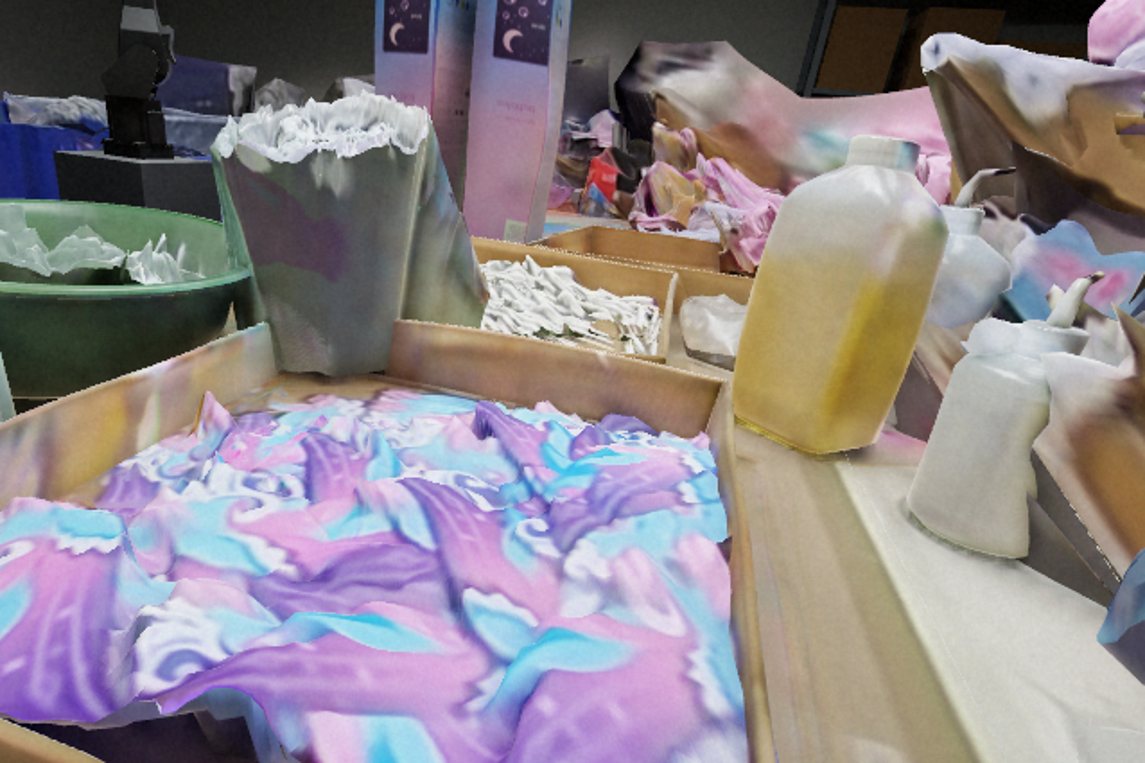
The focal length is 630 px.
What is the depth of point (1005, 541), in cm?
35.6
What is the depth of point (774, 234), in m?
0.454
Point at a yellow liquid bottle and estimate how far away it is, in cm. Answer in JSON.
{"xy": [874, 304], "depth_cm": 41.0}
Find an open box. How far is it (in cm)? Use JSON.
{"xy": [532, 38], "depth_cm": 80.7}
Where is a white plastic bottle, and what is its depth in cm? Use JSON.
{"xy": [975, 489], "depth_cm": 35.6}
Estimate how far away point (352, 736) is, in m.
0.175
